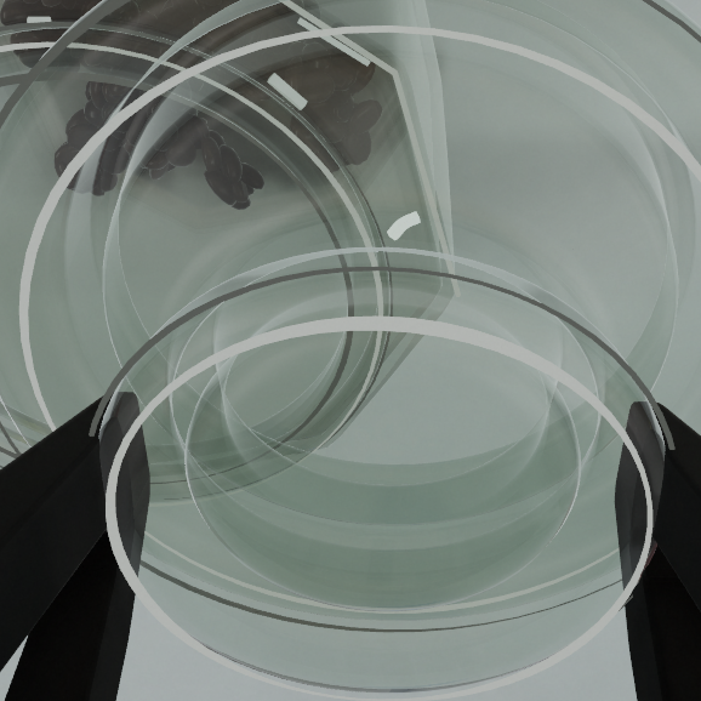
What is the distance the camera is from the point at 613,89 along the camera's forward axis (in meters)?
0.10

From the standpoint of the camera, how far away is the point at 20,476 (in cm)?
9.0

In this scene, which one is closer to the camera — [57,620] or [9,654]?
[9,654]

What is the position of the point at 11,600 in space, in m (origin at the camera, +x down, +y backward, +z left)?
(0.018, -0.081, 0.025)

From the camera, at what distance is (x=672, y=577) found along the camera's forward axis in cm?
10.4

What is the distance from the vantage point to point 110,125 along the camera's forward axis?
0.339ft

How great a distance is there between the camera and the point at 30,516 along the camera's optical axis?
84 mm

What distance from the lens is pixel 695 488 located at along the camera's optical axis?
0.291 feet

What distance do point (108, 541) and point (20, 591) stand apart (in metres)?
0.02

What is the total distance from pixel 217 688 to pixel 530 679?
13.0 cm

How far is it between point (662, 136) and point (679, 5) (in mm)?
194

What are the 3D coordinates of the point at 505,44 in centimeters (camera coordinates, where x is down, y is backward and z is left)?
(-2.8, -9.6, -1.4)

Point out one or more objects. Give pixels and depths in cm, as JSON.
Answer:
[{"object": "clear jar lid", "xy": [563, 224], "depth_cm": 10.5}]

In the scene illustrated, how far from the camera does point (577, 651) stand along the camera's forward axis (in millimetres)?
432

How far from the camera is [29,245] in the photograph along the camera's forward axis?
4.43 inches
